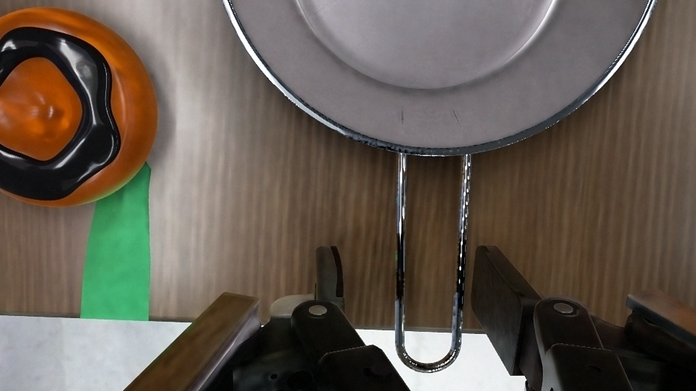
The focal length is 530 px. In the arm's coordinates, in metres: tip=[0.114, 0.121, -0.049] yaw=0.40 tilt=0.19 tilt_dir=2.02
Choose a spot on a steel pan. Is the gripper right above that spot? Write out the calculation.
Steel pan: pixel (481, 67)
Going straight down, the gripper lands at: (395, 255)
Gap right in the picture ≈ 0.028 m
Gap up in the picture ≈ 0.065 m
Picture right, in the arm's axes = (cos(yaw), sin(yaw)) = (cos(0.40), sin(0.40)) = (0.921, 0.389)
Picture up, in the arm's axes = (-sin(yaw), cos(yaw)) = (-0.389, 0.921)
Move = gap right × picture right + gap up × picture up = 0.028 × (0.921, 0.389) + 0.065 × (-0.389, 0.921) = (0.001, 0.071) m
Target = tip + move = (0.114, 0.121) + (0.001, 0.071) = (0.115, 0.192) m
Length of the move = √(0.001² + 0.071²) = 0.071 m
Lined up (within 0.02 m)? 0.071 ≥ 0.02, so no
